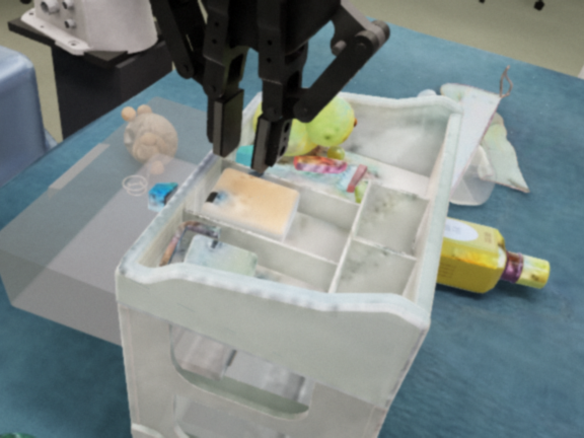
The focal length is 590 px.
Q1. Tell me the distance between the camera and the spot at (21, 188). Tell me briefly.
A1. 653 millimetres, roughly.

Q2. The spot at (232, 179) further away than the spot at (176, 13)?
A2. yes

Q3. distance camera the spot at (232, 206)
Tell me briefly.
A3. 353 millimetres from the camera.

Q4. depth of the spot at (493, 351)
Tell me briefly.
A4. The camera is 572 millimetres from the spot at (493, 351).

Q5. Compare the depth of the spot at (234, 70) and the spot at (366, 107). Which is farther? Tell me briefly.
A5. The spot at (366, 107) is farther.

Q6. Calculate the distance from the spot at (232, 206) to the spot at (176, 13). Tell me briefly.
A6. That's roughly 113 millimetres.

